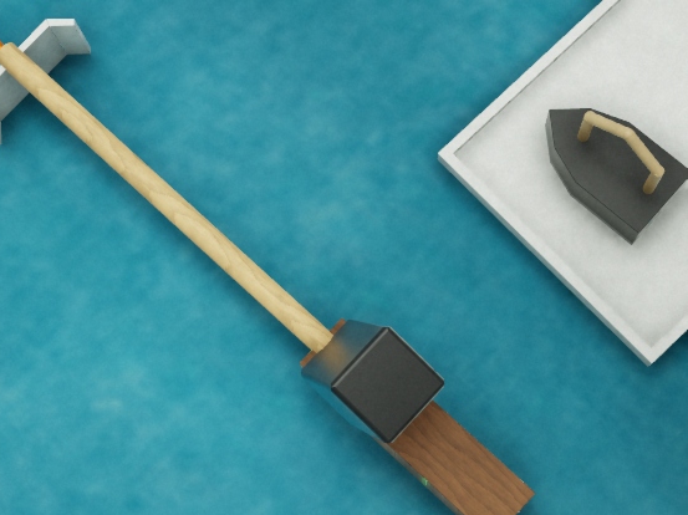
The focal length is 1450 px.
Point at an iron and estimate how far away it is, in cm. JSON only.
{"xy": [601, 157], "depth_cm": 52.3}
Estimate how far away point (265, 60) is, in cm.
56.5
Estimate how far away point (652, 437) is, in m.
0.523
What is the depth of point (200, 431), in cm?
53.8
